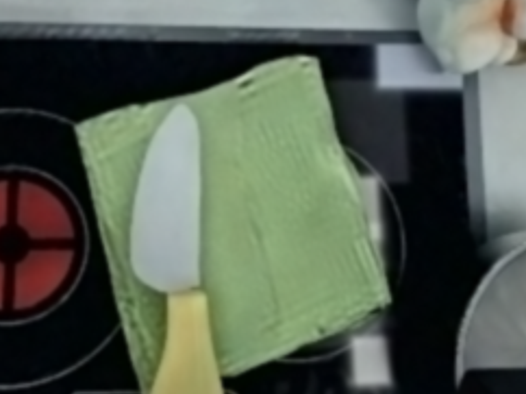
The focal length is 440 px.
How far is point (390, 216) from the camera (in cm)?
18.4
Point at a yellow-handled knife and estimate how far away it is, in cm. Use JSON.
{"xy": [164, 170], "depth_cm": 17.0}
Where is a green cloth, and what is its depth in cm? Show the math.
Pixel: (285, 229)
Opposite edges: (191, 93), (273, 358)
Apparent size = sqrt((273 - 191)^2 + (358 - 93)^2) = 277 px
Real size ≈ 10.7 cm
Distance = focal length * real size / apparent size = 440 * 10.7 / 277 = 17.0 cm
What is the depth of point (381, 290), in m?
0.171
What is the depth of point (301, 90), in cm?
17.8
